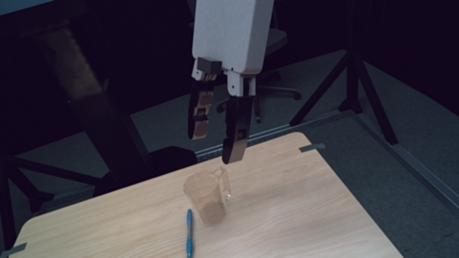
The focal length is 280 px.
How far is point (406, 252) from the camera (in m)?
1.087
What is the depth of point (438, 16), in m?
1.564
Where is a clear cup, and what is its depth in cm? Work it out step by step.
Location: (210, 210)
Edge pixels: (203, 170), (214, 225)
Span in pixels = √((214 - 203)² + (225 - 170)²) = 56 px
Real span ≈ 12.2 cm
Distance from the camera = focal length × real span / span in pixels = 280 × 12.2 / 56 = 61.0 cm
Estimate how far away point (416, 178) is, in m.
1.331
